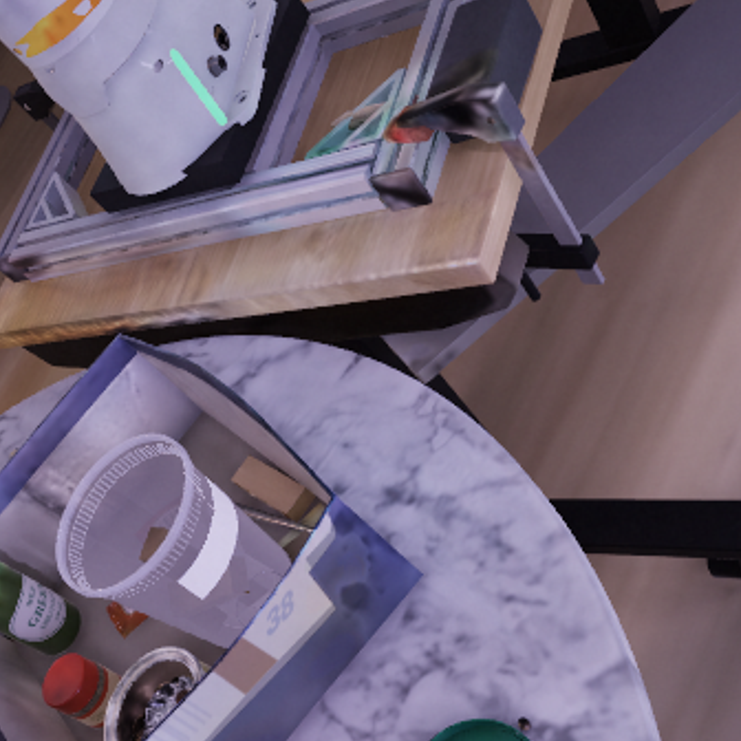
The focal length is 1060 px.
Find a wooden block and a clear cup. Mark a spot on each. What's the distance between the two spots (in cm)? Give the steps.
Wooden block: pixel (285, 490), depth ≈ 80.4 cm
Clear cup: pixel (106, 548), depth ≈ 74.0 cm
Offset in the image plane ≈ 13.1 cm
Depth offset = 80.4 - 74.0 = 6.4 cm
Total distance = √(offset in the image plane² + depth offset²) = √(13.1² + 6.4²) = 14.6 cm
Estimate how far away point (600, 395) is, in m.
1.629
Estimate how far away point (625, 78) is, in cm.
104.7
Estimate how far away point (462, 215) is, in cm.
79.3
